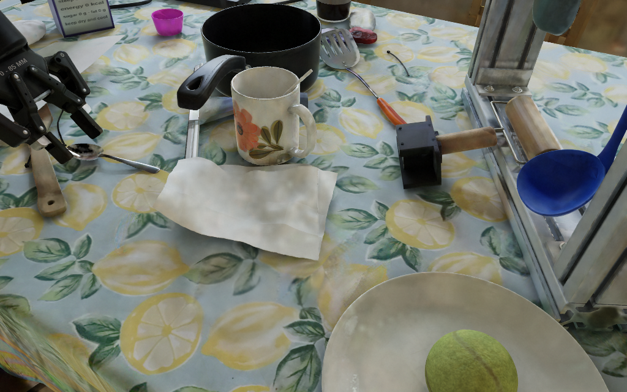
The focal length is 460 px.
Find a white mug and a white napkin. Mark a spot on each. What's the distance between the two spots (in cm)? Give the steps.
White mug: pixel (257, 106), depth ≈ 53.7 cm
White napkin: pixel (293, 195), depth ≈ 53.9 cm
Offset in the image plane ≈ 11.1 cm
Depth offset = 53.9 - 53.7 = 0.2 cm
Total distance = √(offset in the image plane² + depth offset²) = √(11.1² + 0.2²) = 11.1 cm
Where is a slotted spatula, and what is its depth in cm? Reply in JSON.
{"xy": [334, 62], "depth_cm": 80.8}
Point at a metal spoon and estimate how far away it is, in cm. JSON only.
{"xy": [92, 150], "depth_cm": 60.8}
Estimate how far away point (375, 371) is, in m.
0.383
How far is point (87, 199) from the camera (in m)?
0.545
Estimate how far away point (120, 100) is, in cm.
71.2
